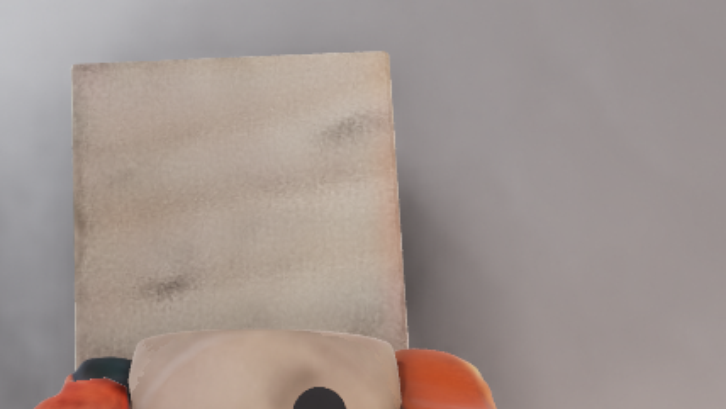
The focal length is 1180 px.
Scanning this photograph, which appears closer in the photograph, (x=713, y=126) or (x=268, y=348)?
(x=268, y=348)

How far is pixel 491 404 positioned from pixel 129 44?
0.135 m

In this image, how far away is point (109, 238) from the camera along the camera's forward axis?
173mm

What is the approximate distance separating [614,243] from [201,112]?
0.092 m

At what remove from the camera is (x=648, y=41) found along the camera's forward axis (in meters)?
0.241

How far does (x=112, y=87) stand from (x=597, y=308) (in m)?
0.104

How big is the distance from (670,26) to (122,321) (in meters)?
0.130

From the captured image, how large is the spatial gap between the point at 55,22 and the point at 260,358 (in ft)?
0.446

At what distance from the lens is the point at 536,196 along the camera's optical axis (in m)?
0.232

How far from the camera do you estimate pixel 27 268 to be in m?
0.220

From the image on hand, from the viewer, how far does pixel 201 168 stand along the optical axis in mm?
176

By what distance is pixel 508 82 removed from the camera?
0.236 m

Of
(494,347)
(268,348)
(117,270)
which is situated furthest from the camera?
(494,347)

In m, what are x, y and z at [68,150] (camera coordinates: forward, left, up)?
(0.226, 0.057, 0.011)

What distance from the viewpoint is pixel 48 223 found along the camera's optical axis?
222mm

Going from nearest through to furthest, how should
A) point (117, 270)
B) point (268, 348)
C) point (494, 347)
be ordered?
point (268, 348) → point (117, 270) → point (494, 347)

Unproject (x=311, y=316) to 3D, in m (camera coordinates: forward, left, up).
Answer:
(0.173, 0.008, -0.016)

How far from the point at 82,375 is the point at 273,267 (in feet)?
0.190

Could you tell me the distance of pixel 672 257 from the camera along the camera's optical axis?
232 mm

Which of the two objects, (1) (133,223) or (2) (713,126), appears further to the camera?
(2) (713,126)

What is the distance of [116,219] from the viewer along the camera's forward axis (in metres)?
0.173

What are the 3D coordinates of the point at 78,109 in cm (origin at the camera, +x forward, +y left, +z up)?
(17.6, 4.3, 1.4)
